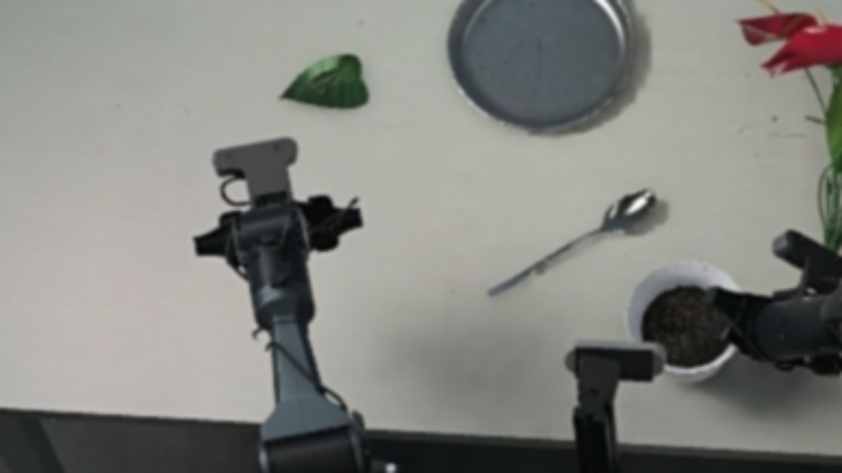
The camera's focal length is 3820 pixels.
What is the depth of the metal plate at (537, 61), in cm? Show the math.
True size ≈ 20.0 cm
Opposite edges: (447, 45), (635, 45)
Apparent size = 635 − 447 = 188 px
Depth = focal length × true size / apparent size = 3820 × 20.0 / 188 = 406.4 cm
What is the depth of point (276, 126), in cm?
403.0
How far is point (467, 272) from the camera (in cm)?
396.0
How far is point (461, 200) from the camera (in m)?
3.992
